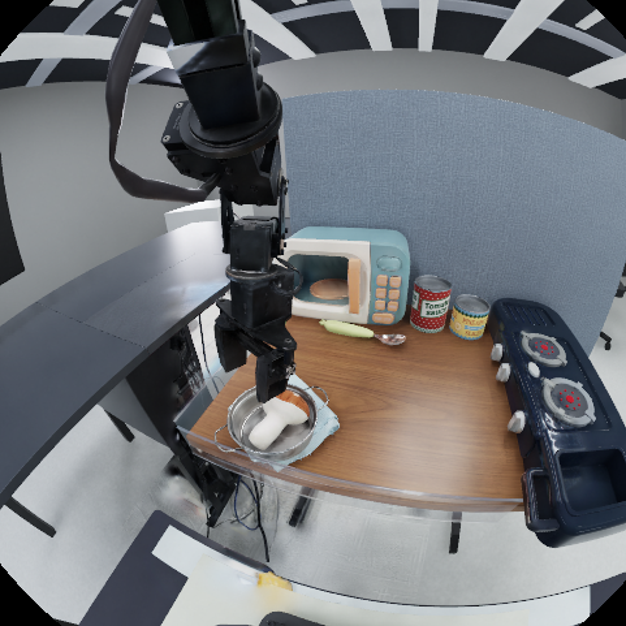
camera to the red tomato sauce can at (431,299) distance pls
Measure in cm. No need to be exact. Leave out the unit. 43
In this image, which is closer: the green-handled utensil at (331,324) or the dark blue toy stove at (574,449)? dark blue toy stove
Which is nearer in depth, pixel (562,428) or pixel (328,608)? pixel (328,608)
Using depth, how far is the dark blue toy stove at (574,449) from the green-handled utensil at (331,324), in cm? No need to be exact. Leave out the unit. 41
